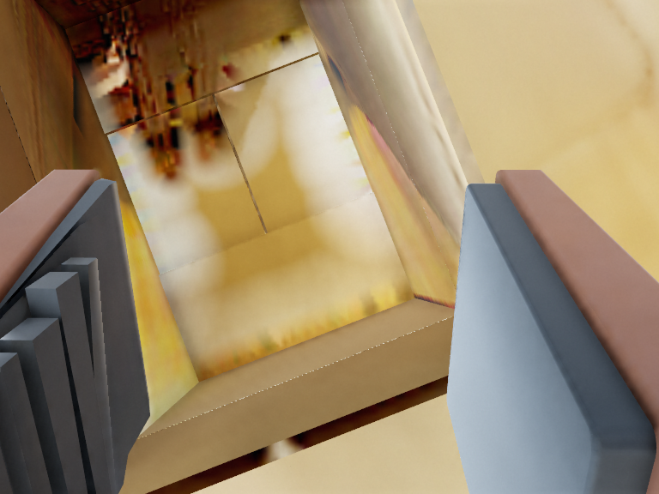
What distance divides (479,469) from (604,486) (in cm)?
2.6

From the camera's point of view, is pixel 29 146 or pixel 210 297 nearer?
pixel 29 146

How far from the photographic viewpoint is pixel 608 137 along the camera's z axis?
0.791ft

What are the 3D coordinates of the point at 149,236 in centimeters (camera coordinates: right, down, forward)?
(-5.9, -0.4, 23.5)

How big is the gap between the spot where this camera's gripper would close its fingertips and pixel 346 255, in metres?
0.161

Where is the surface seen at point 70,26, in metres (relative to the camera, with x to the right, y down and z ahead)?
(-0.084, -0.072, 0.234)

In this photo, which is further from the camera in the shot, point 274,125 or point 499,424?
point 274,125

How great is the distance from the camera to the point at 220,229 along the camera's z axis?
0.773 ft

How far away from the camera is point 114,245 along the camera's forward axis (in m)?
0.064

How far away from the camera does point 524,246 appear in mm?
54

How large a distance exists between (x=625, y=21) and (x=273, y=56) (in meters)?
0.118

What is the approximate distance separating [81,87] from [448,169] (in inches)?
5.82

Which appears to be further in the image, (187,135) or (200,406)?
(187,135)

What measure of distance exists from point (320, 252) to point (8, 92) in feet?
0.354

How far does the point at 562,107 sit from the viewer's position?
0.241 meters

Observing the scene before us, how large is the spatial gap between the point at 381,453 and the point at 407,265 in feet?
0.211

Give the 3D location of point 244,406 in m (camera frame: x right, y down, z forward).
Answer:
(-0.017, 0.032, 0.143)

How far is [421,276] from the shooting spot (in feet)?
0.647

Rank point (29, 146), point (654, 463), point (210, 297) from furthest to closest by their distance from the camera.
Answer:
1. point (210, 297)
2. point (29, 146)
3. point (654, 463)

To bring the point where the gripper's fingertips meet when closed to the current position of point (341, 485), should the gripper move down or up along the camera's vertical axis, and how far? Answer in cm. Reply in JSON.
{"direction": "down", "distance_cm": 7.3}

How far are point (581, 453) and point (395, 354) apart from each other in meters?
0.102

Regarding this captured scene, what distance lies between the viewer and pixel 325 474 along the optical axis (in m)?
0.236

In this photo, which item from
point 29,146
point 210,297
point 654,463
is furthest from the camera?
point 210,297

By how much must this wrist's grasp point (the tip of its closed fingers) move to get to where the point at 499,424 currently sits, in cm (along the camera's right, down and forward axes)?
(1.6, 0.8, -1.8)

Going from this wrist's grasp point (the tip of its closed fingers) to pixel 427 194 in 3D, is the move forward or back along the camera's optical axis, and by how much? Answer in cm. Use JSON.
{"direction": "forward", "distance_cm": 7.2}

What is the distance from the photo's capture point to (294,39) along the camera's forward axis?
23.5cm

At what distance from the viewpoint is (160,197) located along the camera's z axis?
236 mm
